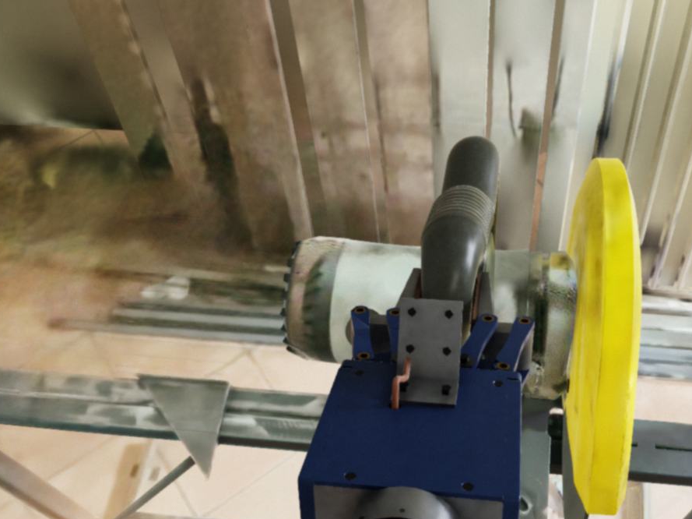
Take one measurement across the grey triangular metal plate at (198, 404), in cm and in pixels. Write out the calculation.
Real span ≈ 7.3 cm
Edge pixels: (181, 420), (233, 384)
Span in the image = √((233 − 181)² + (420 − 384)²) = 63 px
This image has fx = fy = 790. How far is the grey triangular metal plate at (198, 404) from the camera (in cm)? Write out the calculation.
Depth = focal length × real span ÷ span in the image = 790 × 7.3 ÷ 63 = 91.5 cm
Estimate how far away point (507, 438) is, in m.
0.310
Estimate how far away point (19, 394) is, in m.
0.980
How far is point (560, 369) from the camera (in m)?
0.598
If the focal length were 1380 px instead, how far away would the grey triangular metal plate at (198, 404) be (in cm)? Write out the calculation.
Depth = focal length × real span ÷ span in the image = 1380 × 7.3 ÷ 63 = 159.9 cm
